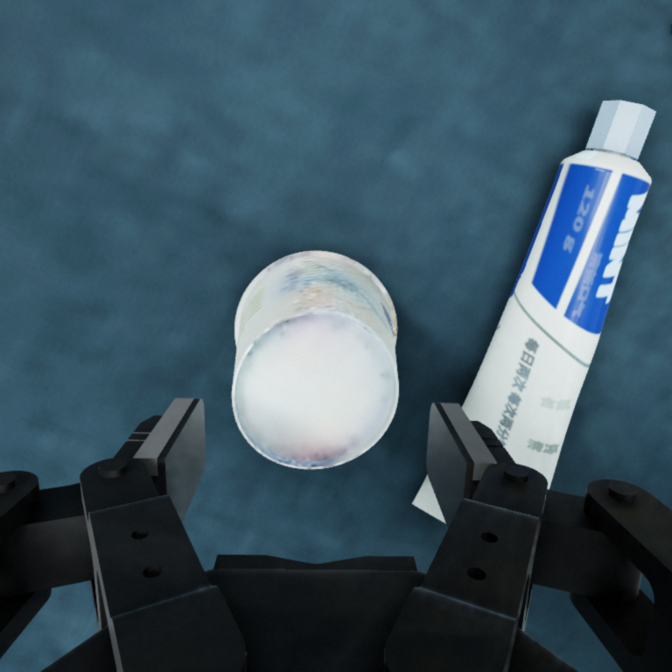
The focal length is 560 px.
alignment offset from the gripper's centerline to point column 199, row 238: left: 52 millimetres; up: 43 millimetres
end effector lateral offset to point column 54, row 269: left: 117 millimetres
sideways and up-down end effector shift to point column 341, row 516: right: 11 millimetres; down: 97 millimetres
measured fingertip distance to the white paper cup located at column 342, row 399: 29 millimetres
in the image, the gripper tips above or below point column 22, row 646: above
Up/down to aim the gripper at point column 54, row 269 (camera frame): up
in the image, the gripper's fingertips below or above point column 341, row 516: above
